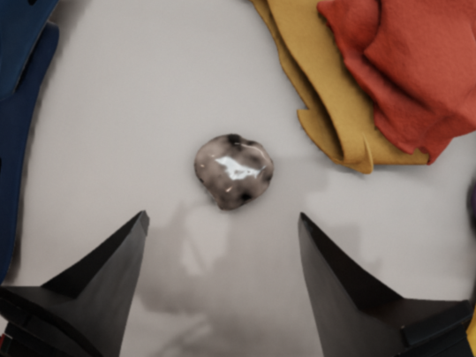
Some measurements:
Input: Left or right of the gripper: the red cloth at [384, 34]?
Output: right
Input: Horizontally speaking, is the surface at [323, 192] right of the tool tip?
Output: yes
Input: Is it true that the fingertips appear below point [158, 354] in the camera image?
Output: no
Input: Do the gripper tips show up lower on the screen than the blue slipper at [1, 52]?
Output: yes
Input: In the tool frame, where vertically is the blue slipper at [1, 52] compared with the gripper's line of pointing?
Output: 9.0 cm up
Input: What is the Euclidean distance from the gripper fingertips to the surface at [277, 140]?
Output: 7.9 cm
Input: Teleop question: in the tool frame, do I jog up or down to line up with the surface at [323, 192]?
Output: down
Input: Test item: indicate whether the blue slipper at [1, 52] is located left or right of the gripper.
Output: left
